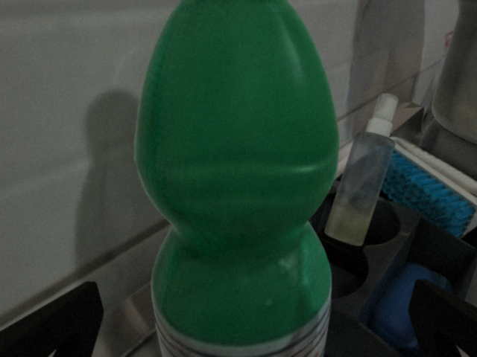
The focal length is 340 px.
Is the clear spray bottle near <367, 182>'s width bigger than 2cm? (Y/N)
Y

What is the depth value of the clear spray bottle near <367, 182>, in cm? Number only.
32.3

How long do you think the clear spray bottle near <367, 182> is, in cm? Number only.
10.8

